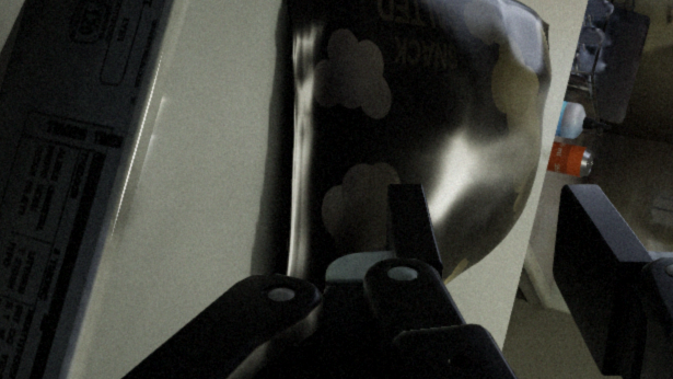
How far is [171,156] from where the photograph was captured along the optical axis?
0.163m

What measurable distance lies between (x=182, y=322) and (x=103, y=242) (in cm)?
3.4

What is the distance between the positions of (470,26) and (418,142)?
43 mm

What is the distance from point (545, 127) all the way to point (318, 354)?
35.4cm

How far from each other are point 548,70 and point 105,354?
0.190 m

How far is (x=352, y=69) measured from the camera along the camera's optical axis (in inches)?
7.95

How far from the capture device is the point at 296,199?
0.657 ft

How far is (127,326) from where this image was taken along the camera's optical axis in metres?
0.161

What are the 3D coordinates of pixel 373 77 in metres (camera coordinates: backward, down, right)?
(-0.207, -0.028, 0.009)

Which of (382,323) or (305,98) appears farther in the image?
(305,98)

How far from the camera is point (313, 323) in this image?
118 mm

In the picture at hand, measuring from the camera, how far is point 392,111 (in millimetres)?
210

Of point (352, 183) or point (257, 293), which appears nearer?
point (257, 293)

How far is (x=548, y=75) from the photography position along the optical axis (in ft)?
0.942

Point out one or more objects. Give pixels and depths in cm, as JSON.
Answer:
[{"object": "dish rack", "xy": [578, 85], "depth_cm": 164.8}]

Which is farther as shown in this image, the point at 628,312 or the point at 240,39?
the point at 240,39

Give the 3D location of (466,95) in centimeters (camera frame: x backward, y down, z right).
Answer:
(-23.0, -2.6, 3.6)

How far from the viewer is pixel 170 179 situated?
0.537 ft
